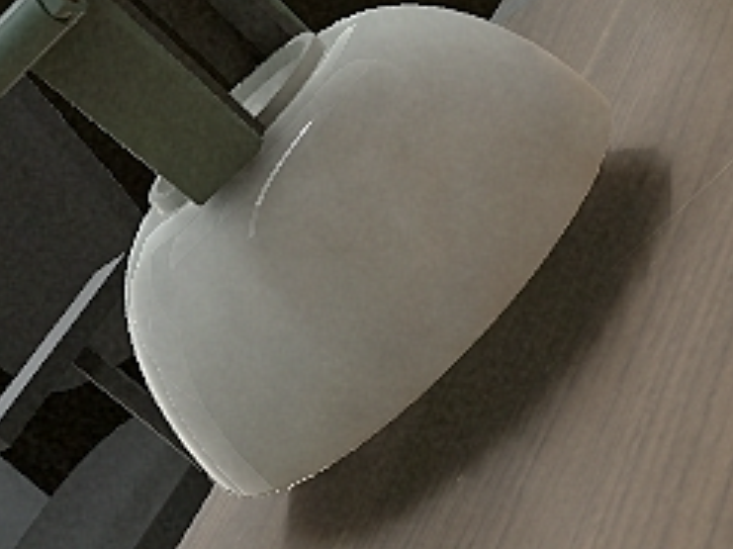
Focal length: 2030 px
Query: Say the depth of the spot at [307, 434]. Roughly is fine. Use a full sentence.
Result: The z-distance from the camera to the spot at [307, 434] is 47 cm.
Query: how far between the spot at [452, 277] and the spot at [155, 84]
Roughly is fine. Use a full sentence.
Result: Between the spot at [452, 277] and the spot at [155, 84], the distance is 8 cm.
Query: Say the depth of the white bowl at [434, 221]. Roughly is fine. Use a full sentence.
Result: The scene depth at the white bowl at [434, 221] is 46 cm.
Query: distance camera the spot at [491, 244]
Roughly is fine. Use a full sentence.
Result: The distance between the lens and the spot at [491, 244] is 46 cm.
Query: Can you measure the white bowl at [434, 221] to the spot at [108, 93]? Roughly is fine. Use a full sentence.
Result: The Euclidean distance from the white bowl at [434, 221] to the spot at [108, 93] measures 8 cm.
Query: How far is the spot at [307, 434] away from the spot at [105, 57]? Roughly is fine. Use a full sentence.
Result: The distance separating the spot at [307, 434] and the spot at [105, 57] is roughly 10 cm.
